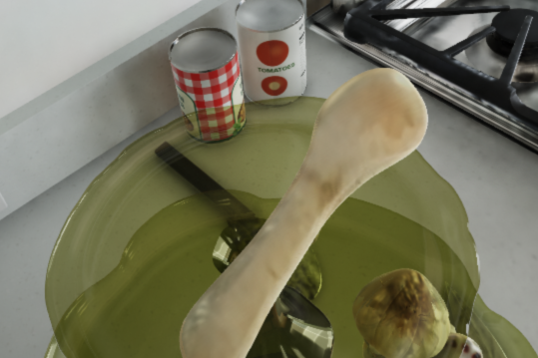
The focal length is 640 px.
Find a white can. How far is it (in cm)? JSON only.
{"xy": [274, 16], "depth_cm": 68.4}
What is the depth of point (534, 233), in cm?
57.6
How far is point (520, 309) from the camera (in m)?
0.530
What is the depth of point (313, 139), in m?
0.378
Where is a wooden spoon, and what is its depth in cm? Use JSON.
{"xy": [239, 305], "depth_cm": 31.1}
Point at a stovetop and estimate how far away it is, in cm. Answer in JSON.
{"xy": [498, 93], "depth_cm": 64.7}
